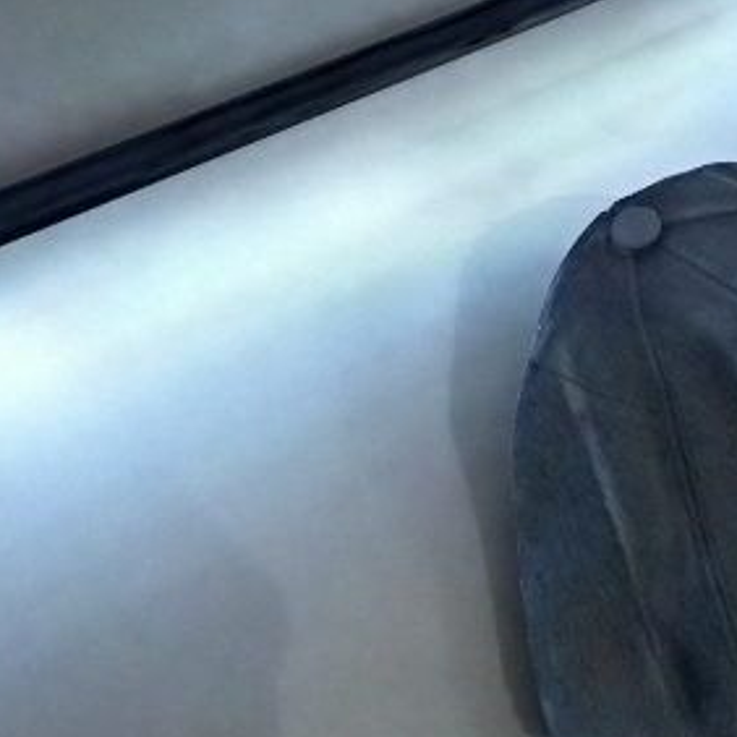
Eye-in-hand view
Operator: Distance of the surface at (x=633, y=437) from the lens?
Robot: About 262 millimeters.
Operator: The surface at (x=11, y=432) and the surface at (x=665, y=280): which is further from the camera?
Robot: The surface at (x=11, y=432).
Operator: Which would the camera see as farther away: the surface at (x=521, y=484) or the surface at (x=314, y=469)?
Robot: The surface at (x=314, y=469).
